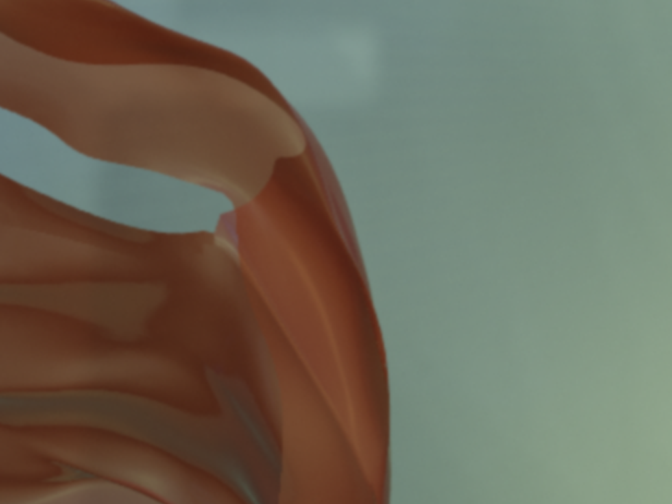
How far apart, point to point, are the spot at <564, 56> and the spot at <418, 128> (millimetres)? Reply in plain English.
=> I get 37 mm.
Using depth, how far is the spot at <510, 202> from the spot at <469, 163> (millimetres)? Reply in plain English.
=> 13 mm or so.
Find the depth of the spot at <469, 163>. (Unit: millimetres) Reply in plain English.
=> The spot at <469, 163> sits about 371 mm away.
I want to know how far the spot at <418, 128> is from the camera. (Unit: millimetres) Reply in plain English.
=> About 374 mm from the camera.
